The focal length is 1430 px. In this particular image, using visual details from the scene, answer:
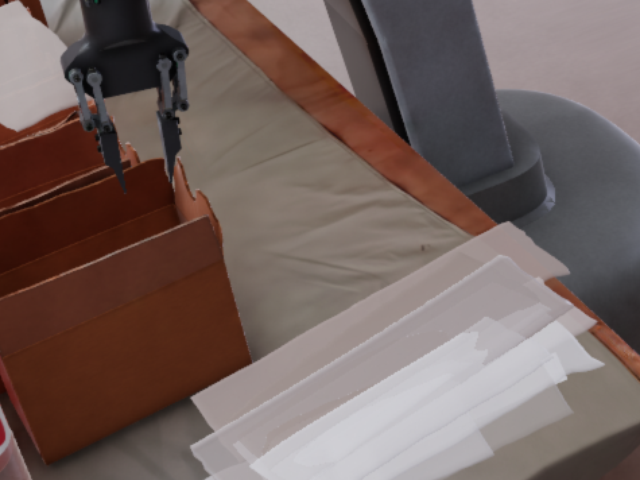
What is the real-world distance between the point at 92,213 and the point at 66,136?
118 millimetres

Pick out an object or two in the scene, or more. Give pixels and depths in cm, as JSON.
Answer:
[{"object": "translucent plastic sheet", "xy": [514, 304], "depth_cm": 132.5}]

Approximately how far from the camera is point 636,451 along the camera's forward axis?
6.109ft

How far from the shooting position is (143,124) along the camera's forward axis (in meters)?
1.73

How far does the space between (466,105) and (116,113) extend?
0.43 m

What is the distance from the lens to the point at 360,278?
142.5cm

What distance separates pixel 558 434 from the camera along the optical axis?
122.0cm

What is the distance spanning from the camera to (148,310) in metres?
1.25

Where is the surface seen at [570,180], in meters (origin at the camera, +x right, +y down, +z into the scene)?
(0.332, -0.079, 1.906)

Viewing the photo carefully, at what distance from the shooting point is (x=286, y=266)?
57.51 inches

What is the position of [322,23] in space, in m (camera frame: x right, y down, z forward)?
(0.005, -0.442, 2.937)

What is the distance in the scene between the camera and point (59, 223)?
1.29 meters

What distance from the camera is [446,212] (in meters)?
1.49
